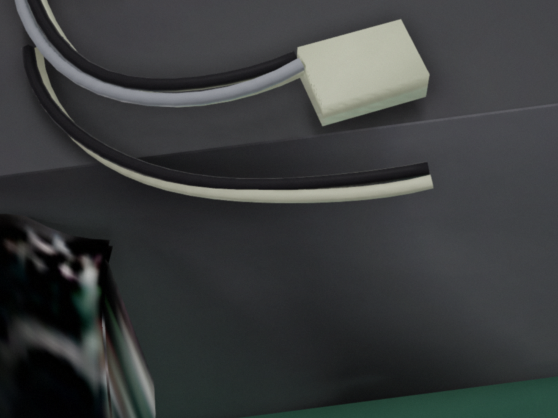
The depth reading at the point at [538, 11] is 8.7in.
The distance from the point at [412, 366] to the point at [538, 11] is 3.7in.
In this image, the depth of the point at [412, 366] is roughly 11.5in.
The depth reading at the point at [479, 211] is 9.4in.
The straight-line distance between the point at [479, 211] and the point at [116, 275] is 2.3in.
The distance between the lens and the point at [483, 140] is 8.6in.
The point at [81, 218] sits 9.1in from the camera.
